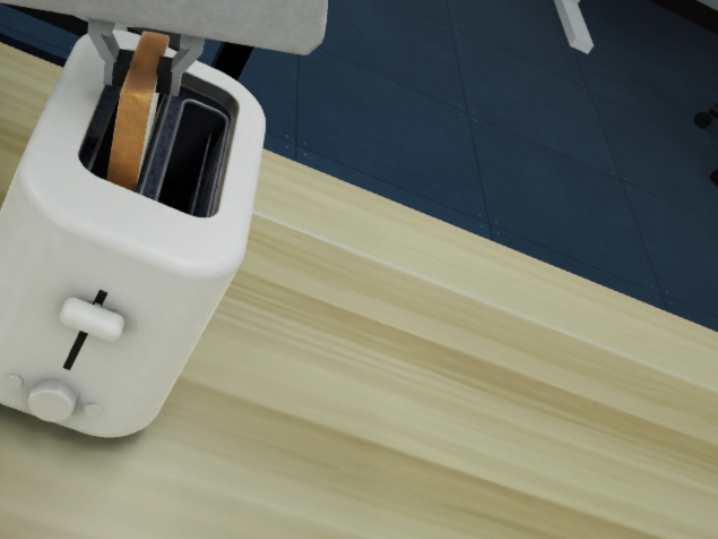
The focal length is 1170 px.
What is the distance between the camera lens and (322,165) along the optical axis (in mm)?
2509

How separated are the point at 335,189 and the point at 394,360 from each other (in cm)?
21.0

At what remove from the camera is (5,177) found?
2.828 ft

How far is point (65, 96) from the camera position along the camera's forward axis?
0.692 m

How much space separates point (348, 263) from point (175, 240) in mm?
360

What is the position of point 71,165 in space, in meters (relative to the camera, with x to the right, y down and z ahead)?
(-0.158, -0.057, 0.647)

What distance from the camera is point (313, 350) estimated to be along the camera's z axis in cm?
88.4

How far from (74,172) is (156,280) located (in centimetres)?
7.6

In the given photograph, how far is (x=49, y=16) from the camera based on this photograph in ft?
3.420

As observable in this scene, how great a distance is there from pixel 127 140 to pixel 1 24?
5.908ft

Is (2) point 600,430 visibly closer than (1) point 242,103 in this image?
No

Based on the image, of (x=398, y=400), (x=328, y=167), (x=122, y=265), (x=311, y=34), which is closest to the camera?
(x=122, y=265)

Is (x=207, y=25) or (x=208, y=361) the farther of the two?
(x=208, y=361)

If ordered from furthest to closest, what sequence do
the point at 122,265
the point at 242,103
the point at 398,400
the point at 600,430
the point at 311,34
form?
the point at 600,430 > the point at 398,400 > the point at 242,103 > the point at 311,34 > the point at 122,265

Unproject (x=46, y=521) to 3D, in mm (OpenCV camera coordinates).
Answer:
(-176, 142, 662)

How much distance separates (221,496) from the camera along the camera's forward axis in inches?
28.98

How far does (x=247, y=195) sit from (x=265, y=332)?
190mm

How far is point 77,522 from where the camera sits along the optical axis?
67.1 centimetres

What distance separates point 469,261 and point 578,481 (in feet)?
0.822

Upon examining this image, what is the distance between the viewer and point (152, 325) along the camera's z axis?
2.139 feet

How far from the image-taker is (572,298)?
1.125 meters

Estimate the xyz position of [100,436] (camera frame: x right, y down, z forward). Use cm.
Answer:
(-15.6, 10.1, 70.7)

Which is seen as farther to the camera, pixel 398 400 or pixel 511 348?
pixel 511 348
